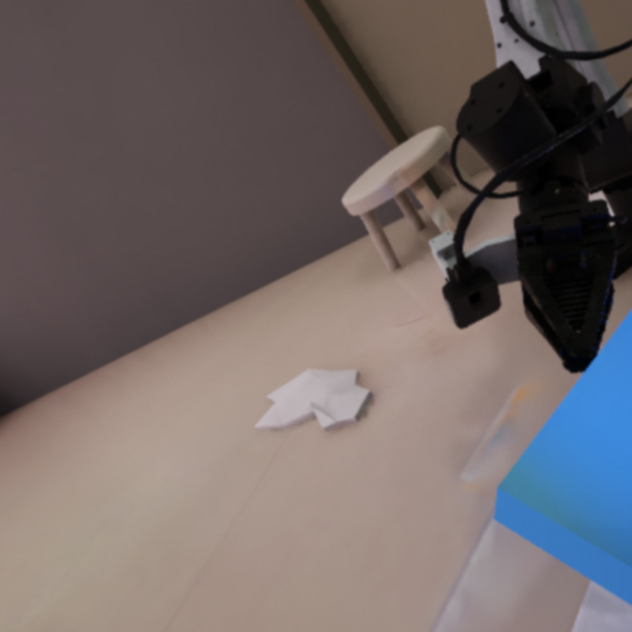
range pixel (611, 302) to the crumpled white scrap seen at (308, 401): 22.6 in.
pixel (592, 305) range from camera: 13.6 in.
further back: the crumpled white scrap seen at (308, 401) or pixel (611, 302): The crumpled white scrap seen at (308, 401).
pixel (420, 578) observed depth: 18.7 in.
